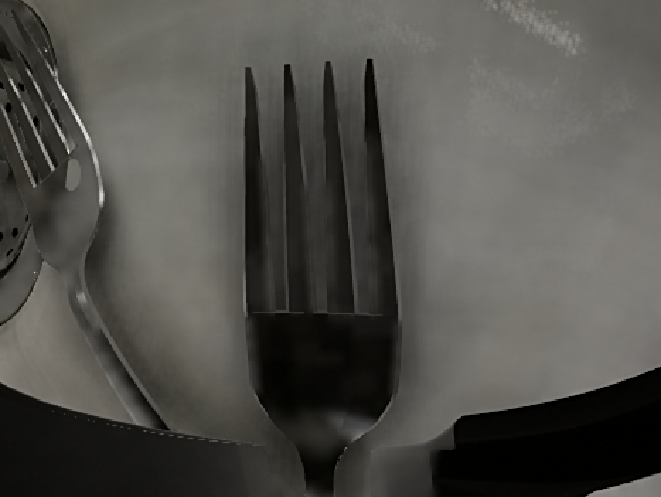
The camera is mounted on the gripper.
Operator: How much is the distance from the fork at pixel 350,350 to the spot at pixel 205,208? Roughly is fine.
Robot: I get 4 centimeters.
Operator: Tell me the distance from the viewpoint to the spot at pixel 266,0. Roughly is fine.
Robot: Roughly 8 centimeters.
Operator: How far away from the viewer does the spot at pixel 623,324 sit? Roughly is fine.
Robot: Somewhere near 7 centimeters.
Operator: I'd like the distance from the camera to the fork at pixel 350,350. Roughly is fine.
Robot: Maybe 8 centimeters.
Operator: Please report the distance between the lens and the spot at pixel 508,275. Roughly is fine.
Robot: That's 8 centimeters.
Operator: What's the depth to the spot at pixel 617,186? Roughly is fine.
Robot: I'd say 7 centimeters.
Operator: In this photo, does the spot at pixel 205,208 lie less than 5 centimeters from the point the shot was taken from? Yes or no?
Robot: no
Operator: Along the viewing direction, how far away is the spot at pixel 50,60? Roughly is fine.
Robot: Close to 10 centimeters.
